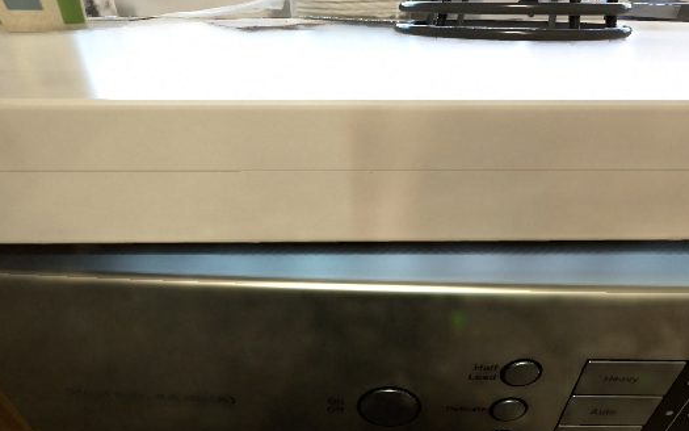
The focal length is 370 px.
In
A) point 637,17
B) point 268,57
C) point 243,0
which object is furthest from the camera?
point 243,0

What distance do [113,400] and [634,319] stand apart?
0.568 feet

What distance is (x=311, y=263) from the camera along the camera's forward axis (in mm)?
111

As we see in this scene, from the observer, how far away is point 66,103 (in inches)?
3.56

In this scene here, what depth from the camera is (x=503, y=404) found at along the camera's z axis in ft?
0.387

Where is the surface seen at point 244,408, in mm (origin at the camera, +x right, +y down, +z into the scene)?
(-35, 69, 130)

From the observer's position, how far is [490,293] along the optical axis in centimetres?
9.9

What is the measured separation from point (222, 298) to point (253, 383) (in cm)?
3.7

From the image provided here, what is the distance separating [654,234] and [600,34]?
0.593 ft

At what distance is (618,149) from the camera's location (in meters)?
0.089

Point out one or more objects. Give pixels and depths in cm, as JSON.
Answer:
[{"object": "paper napkin", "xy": [247, 22], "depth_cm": 39.6}]

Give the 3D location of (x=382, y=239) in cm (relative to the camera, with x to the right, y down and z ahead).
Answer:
(1.1, 0.7, 10.4)

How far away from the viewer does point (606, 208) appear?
9.7cm

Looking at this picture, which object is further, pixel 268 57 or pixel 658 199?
pixel 268 57

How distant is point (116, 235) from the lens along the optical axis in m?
0.106

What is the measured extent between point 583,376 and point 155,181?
0.136 meters

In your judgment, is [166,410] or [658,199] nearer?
[658,199]

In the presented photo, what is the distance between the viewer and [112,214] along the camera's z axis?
0.103m
